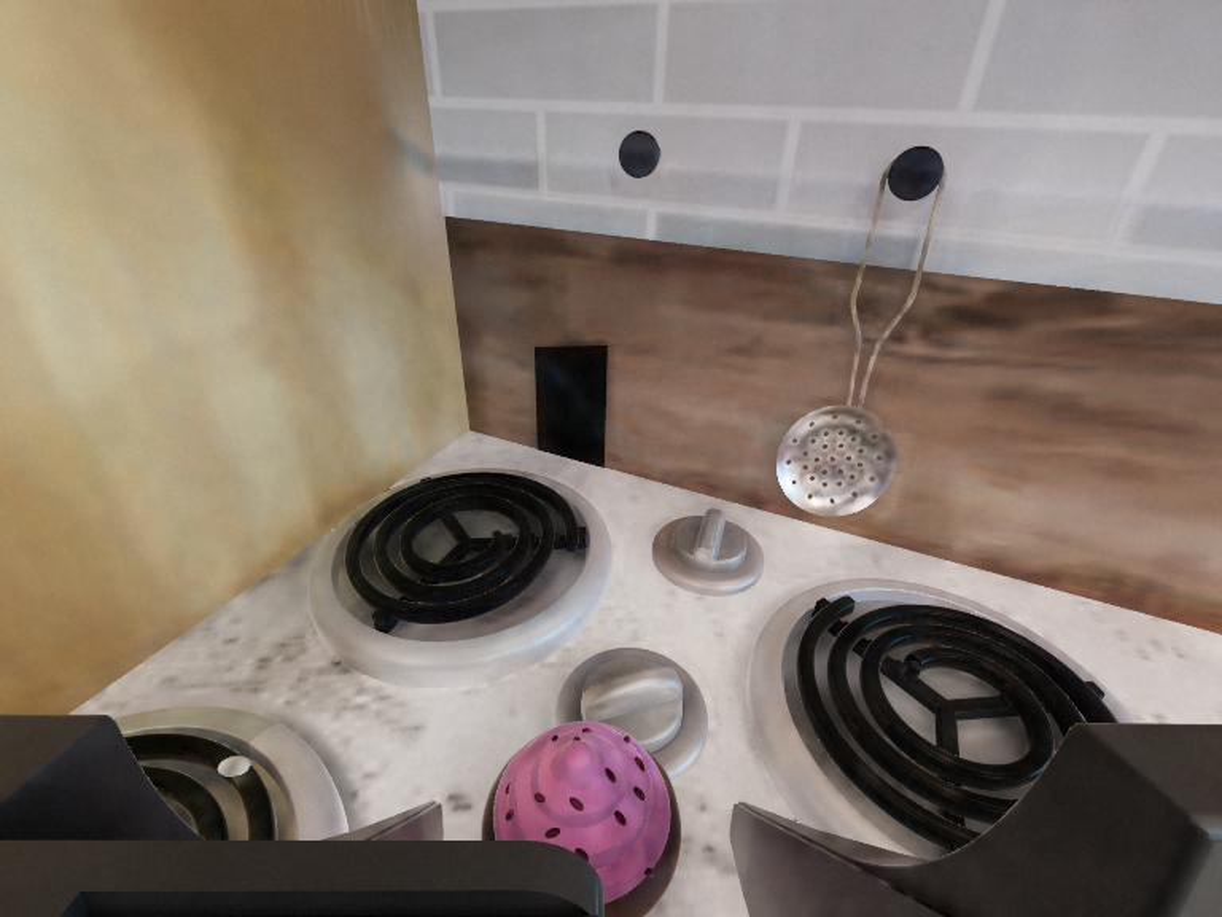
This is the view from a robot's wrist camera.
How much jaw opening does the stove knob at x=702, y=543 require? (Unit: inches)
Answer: about 1.4 in
